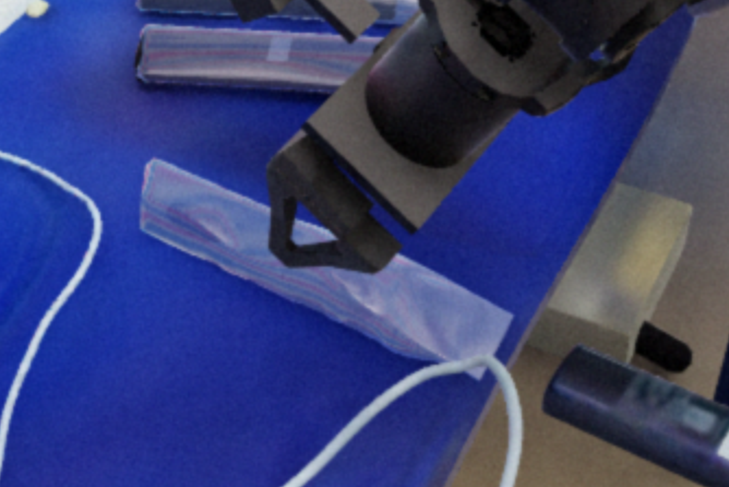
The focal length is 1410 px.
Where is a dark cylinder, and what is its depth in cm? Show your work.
Pixel: (640, 402)
Edges: (675, 473), (709, 399)
Span in pixels = √((709 − 675)² + (473 − 399)²) = 81 px
Real span ≈ 3.9 cm
Distance = focal length × real span ÷ span in pixels = 1410 × 3.9 ÷ 81 = 67.9 cm
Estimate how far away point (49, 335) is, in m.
0.72
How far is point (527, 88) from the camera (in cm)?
55.4
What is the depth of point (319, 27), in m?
0.91
